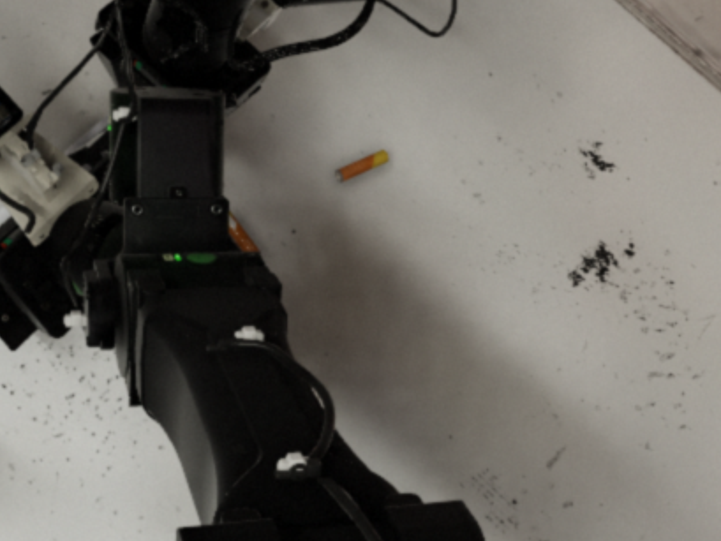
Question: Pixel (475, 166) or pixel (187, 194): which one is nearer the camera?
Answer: pixel (187, 194)

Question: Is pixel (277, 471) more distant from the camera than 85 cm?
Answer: nope

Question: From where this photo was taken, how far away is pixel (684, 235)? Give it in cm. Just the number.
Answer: 90.6

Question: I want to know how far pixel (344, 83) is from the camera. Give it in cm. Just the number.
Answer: 86.0

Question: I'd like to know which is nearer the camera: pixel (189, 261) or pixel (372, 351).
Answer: pixel (189, 261)

